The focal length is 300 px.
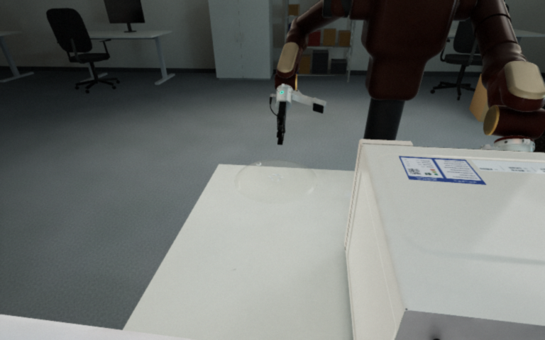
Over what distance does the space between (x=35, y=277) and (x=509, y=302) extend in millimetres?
1940

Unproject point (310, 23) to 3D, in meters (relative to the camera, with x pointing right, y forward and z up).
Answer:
(0.147, 1.141, 0.566)

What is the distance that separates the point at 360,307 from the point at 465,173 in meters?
0.234

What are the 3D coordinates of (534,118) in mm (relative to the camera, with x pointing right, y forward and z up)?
(485, 548, 95)

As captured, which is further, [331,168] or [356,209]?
[331,168]

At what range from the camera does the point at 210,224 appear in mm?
709

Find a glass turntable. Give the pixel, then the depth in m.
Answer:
[277, 176], 0.867 m

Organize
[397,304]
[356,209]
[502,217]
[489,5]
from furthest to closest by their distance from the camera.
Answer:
1. [489,5]
2. [356,209]
3. [502,217]
4. [397,304]

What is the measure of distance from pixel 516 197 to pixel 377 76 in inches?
31.69

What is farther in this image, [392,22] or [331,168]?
[331,168]

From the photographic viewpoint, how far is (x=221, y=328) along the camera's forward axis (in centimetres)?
48.7

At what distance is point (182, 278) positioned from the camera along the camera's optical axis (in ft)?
1.882

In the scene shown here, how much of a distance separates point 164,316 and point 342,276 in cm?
33.0

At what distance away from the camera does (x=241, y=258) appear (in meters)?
0.614

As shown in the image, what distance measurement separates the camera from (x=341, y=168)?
2399 millimetres

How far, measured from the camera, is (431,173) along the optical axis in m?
0.402

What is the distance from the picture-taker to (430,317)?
232 mm

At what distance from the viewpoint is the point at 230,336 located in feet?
1.560
